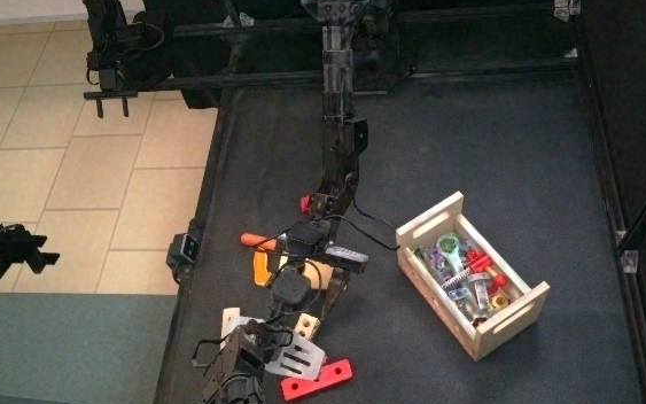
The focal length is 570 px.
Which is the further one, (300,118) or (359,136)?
(300,118)

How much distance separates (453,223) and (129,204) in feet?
4.872

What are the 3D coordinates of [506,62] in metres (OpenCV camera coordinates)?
(0.377, -0.286, 1.164)

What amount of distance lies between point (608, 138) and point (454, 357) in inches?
19.96

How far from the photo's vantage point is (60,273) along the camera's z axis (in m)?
1.993

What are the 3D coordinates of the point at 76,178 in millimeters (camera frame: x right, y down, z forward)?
(-953, -91, 2211)

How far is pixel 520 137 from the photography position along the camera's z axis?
42.74 inches

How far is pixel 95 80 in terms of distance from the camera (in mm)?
2486

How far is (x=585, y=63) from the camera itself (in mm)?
1131

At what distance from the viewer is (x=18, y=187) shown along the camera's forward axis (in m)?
2.231

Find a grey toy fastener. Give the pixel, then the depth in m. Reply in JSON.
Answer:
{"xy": [473, 280], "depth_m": 0.870}

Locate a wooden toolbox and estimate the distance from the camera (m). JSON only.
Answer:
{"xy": [438, 216], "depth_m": 0.923}

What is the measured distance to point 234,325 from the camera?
0.830m

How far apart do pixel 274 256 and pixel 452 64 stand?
0.546 meters

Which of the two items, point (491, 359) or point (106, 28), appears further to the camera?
point (106, 28)

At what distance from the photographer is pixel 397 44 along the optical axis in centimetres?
116.5

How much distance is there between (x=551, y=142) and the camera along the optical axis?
106.8 centimetres

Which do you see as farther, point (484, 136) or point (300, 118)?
point (300, 118)

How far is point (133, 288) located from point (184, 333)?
101.9cm

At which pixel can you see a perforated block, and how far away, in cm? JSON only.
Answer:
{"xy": [326, 371], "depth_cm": 89.7}
